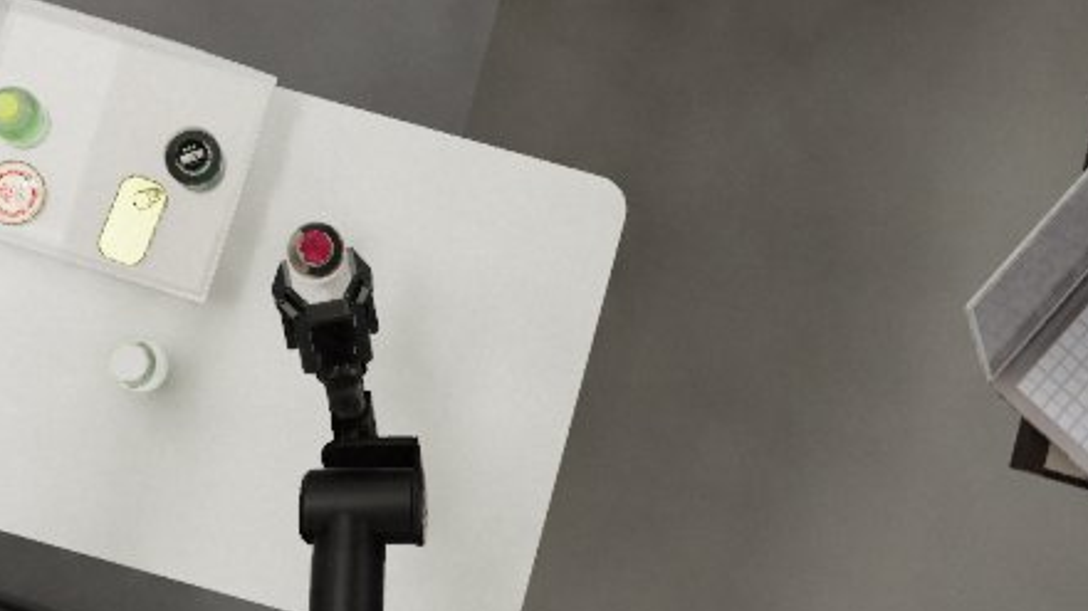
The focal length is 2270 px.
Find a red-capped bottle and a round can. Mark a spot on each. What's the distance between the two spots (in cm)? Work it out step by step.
Red-capped bottle: pixel (340, 253), depth ≈ 252.6 cm
Round can: pixel (21, 204), depth ≈ 258.6 cm
Gap across the image ≈ 36.9 cm
Depth gap = 258.6 - 252.6 = 6.0 cm
Distance = sqrt(gap across the image^2 + depth gap^2) = sqrt(36.9^2 + 6.0^2) = 37.4 cm
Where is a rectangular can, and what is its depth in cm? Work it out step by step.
Location: (127, 216)
Opposite edges: (116, 262), (150, 178)
Size in the image = sqrt((150 - 116)^2 + (262 - 178)^2) = 91 px
Real size ≈ 10.2 cm
Distance = focal length * real size / size in the image = 2270 * 10.2 / 91 = 254.4 cm
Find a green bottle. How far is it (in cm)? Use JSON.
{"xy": [25, 134], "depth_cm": 252.3}
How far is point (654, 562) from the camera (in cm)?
336.4
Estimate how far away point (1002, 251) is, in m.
3.422
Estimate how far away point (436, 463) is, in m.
2.594
